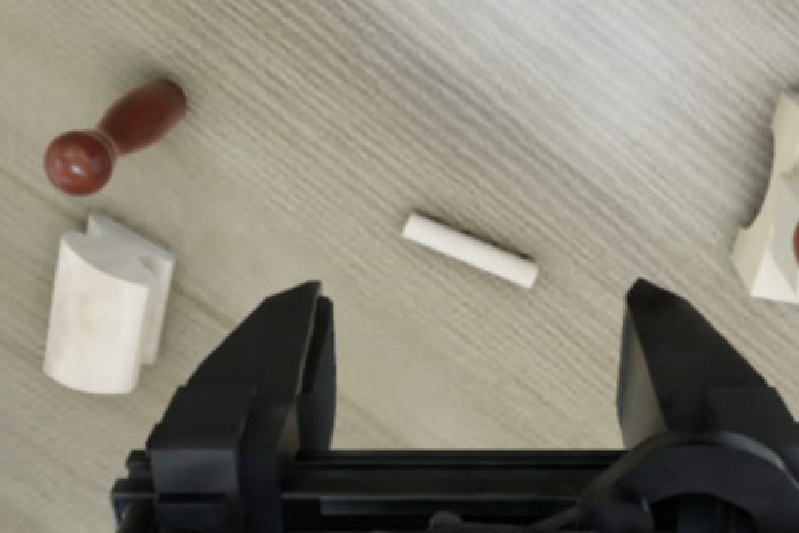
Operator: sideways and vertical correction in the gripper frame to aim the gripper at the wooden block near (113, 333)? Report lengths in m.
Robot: left 0.119 m / down 0.074 m
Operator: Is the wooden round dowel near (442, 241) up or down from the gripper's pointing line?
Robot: down
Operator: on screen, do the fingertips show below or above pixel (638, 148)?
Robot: below
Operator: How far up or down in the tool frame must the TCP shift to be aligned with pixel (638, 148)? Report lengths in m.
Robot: down 0.015 m
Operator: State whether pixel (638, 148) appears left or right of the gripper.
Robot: right
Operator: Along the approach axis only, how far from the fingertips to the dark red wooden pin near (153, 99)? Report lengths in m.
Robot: approximately 0.133 m
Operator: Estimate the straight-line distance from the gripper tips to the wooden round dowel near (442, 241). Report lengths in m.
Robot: approximately 0.147 m
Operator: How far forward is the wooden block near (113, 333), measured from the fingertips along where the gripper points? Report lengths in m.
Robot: approximately 0.125 m
